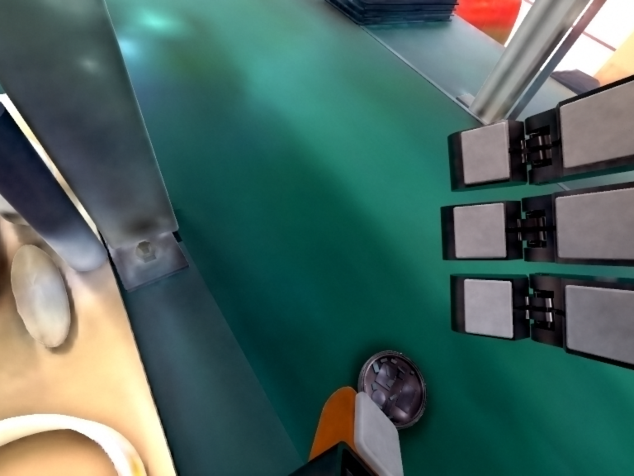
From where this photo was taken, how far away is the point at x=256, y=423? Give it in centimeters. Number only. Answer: 15.4
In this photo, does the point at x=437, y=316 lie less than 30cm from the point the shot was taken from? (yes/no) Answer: yes
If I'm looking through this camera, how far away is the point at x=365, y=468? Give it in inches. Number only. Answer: 3.4
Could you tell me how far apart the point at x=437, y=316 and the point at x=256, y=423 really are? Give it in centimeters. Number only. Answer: 13.2
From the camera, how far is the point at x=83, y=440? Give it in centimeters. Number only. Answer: 14.0
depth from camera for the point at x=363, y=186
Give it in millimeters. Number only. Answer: 270
